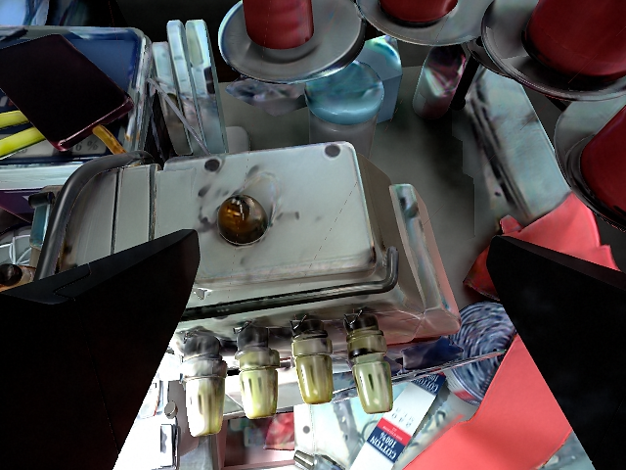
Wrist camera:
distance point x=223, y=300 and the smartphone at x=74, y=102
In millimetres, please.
Roughly 262 millimeters in a straight line.
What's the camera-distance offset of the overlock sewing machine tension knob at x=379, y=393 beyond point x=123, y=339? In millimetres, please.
It's 109 millimeters farther away.
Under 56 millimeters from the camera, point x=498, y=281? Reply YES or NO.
NO
